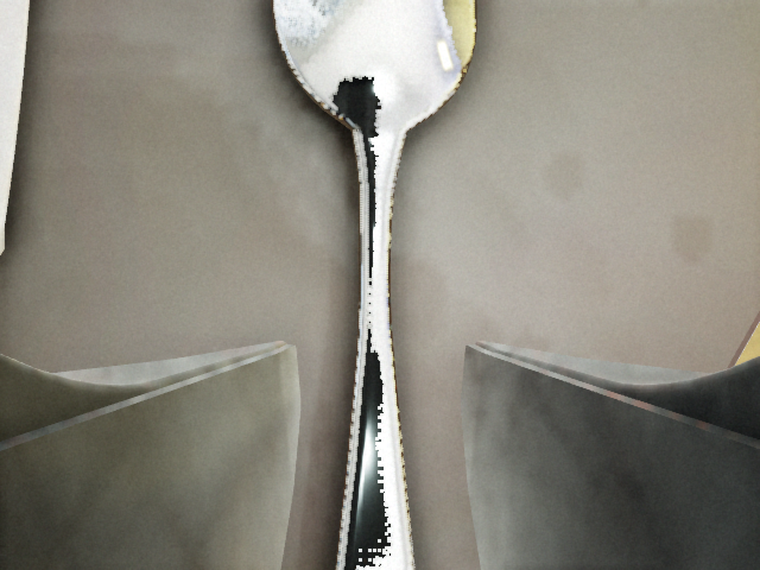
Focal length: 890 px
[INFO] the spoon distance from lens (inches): 5.6
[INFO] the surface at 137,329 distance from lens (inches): 5.7
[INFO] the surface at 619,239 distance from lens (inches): 6.3
